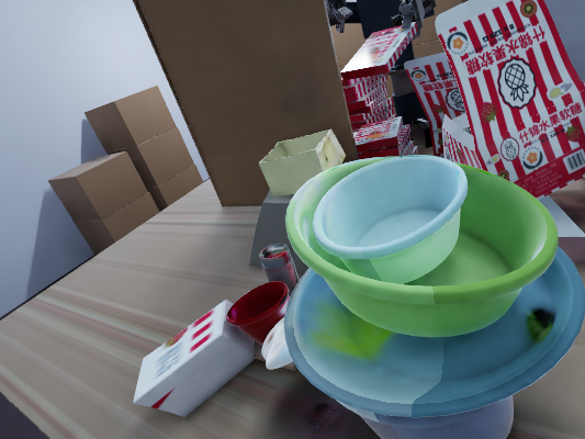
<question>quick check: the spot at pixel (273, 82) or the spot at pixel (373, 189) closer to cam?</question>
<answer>I'd say the spot at pixel (373, 189).</answer>
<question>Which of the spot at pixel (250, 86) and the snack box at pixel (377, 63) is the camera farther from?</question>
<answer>My answer is the spot at pixel (250, 86).</answer>
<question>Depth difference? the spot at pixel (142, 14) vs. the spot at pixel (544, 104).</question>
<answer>I'd say 48.3 centimetres.</answer>
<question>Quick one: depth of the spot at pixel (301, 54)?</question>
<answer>Somewhere near 93.2 centimetres.</answer>
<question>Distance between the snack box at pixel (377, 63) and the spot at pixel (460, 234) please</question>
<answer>Best guess: 57.3 centimetres.</answer>
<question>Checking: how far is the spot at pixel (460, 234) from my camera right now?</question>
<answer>Estimated at 52.2 centimetres.</answer>
